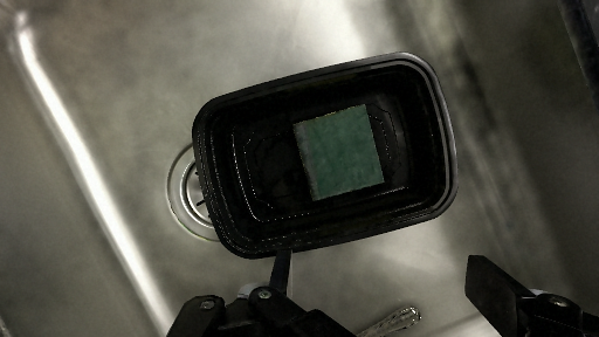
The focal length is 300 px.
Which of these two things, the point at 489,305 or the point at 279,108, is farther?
the point at 279,108

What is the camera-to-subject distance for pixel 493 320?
12.5 cm

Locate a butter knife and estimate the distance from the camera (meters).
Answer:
[413,314], 0.319 meters

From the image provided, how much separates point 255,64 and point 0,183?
0.773ft

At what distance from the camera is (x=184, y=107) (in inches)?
12.36

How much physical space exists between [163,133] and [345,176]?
0.196 metres

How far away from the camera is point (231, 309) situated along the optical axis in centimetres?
10.5

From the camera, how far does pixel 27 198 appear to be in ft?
0.826

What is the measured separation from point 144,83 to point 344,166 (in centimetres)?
22.3

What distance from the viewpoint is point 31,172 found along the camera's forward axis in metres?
0.265

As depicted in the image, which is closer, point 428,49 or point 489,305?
point 489,305

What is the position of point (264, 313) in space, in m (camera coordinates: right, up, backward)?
(-0.011, -0.045, -0.094)

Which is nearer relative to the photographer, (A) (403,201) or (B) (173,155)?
(A) (403,201)

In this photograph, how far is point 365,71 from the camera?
0.858ft

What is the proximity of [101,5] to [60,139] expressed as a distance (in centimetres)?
14.2

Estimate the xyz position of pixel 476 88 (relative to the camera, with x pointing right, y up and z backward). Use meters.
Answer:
(0.171, 0.078, -0.290)

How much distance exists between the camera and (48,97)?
304 mm

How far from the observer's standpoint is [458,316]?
329 mm
